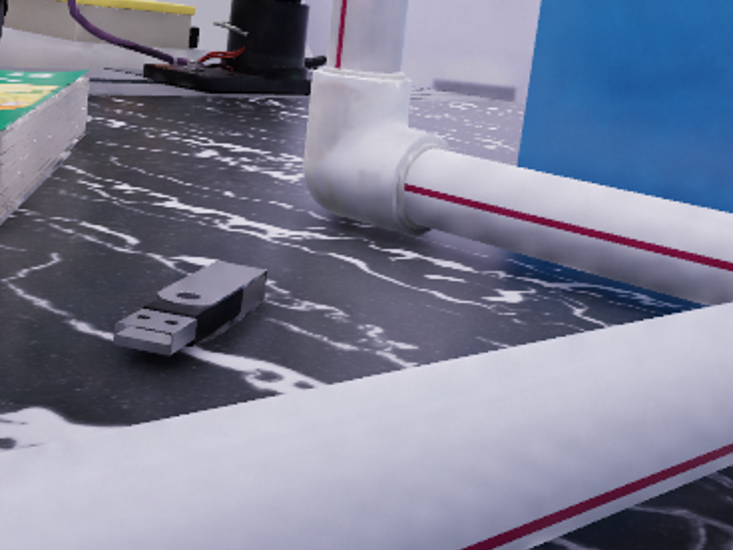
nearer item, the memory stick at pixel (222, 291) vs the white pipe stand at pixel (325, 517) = The white pipe stand.
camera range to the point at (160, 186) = 42 centimeters.
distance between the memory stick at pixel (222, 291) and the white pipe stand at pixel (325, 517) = 14 centimeters.
